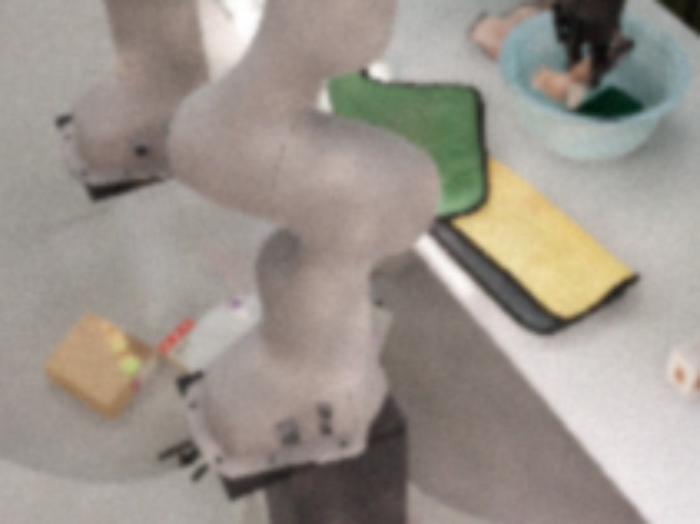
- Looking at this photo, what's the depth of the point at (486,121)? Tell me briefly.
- About 1.61 m from the camera.
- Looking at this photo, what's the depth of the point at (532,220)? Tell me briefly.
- About 1.43 m from the camera.
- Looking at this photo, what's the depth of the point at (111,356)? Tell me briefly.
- About 2.21 m from the camera.
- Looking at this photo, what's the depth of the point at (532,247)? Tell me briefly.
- About 1.40 m from the camera.
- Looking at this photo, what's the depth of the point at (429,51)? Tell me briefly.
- About 1.72 m from the camera.
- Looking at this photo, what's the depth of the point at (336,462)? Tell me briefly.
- About 1.27 m from the camera.
